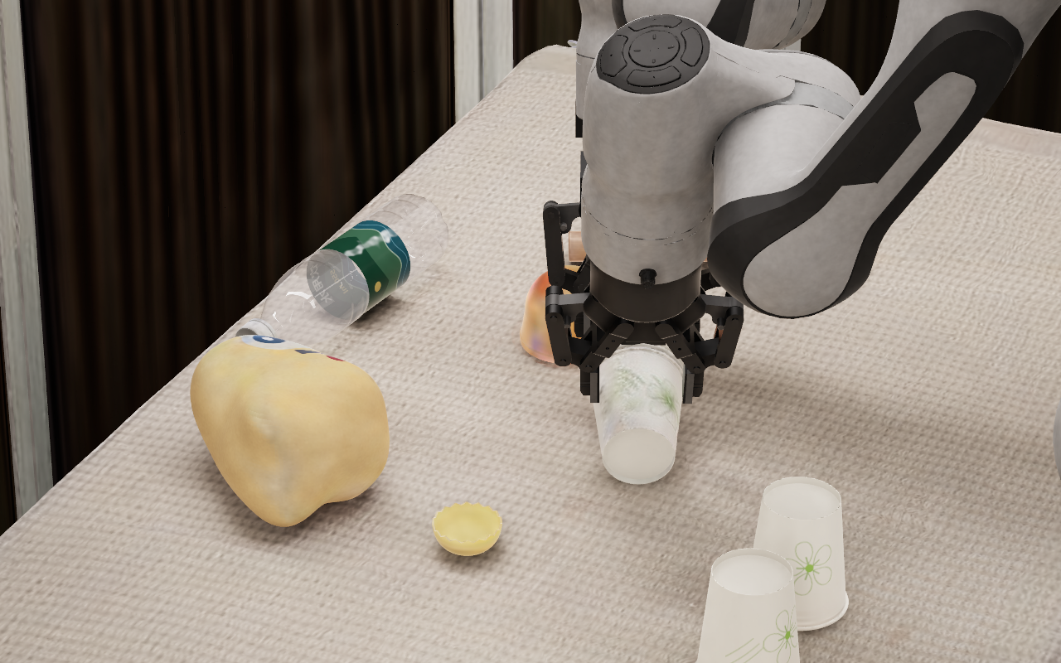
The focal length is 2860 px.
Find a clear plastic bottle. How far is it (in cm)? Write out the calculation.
Location: (323, 312)
Endpoints: (326, 244), (372, 307)
Size in pixels = √((372 - 326)² + (307 - 244)²) = 78 px
True size ≈ 6.0 cm
Depth = focal length · true size / size in pixels = 2860 · 6.0 / 78 = 220.0 cm
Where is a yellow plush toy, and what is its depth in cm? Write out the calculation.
Location: (307, 457)
Endpoints: (254, 334), (332, 502)
Size in pixels = √((332 - 254)² + (502 - 334)²) = 185 px
True size ≈ 13.8 cm
Depth = focal length · true size / size in pixels = 2860 · 13.8 / 185 = 213.3 cm
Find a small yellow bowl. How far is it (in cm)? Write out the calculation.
Location: (467, 519)
Endpoints: (432, 528), (501, 528)
Size in pixels = 501 - 432 = 69 px
True size ≈ 4.7 cm
Depth = focal length · true size / size in pixels = 2860 · 4.7 / 69 = 194.8 cm
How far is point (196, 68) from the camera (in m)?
2.561
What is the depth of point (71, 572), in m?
1.950
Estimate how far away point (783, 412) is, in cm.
212.5
